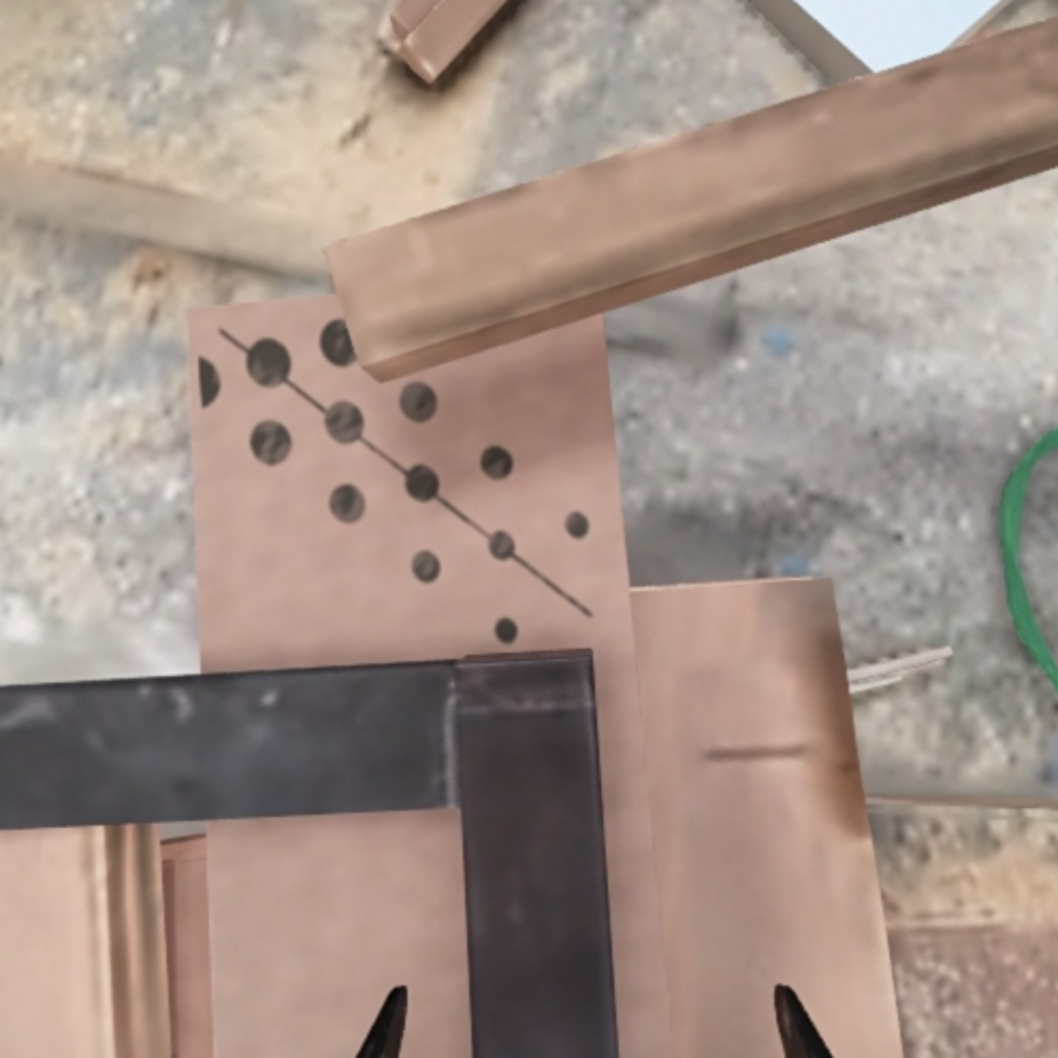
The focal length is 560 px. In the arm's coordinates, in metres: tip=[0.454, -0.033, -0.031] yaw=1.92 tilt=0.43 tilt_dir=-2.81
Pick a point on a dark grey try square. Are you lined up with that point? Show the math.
Dark grey try square: pixel (540, 860)
Spot straight below the gripper: (583, 863)
Offset right in the image ≈ -0.010 m
Offset up in the image ≈ 0.001 m
Image right, in the arm's axes = (cos(yaw), sin(yaw)) = (cos(1.92), sin(1.92)) = (-0.342, 0.940)
Image up, in the arm's axes = (-sin(yaw), cos(yaw)) = (-0.940, -0.342)
Move = offset right × image right + offset up × image up = -0.010 × (-0.342, 0.940) + 0.001 × (-0.940, -0.342) = (0.002, -0.010) m
Target = tip + move = (0.454, -0.033) + (0.002, -0.010) = (0.456, -0.043) m
Distance to move = √(0.002² + (-0.010)²) = 0.010 m
Lined up (within 0.02 m)? 0.010 < 0.02, so yes
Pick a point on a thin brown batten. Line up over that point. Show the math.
Thin brown batten: pixel (510, 254)
Spot straight below the gripper: (583, 863)
Offset right in the image ≈ -0.014 m
Offset up in the image ≈ 0.130 m
Image right, in the arm's axes = (cos(yaw), sin(yaw)) = (cos(1.92), sin(1.92)) = (-0.342, 0.940)
Image up, in the arm's axes = (-sin(yaw), cos(yaw)) = (-0.940, -0.342)
Move = offset right × image right + offset up × image up = -0.014 × (-0.342, 0.940) + 0.130 × (-0.940, -0.342) = (-0.117, -0.058) m
Target = tip + move = (0.454, -0.033) + (-0.117, -0.058) = (0.337, -0.091) m
Distance to move = √((-0.117)² + (-0.058)²) = 0.131 m
Lined up before the move (within 0.02 m)? 0.131 ≥ 0.02, so no
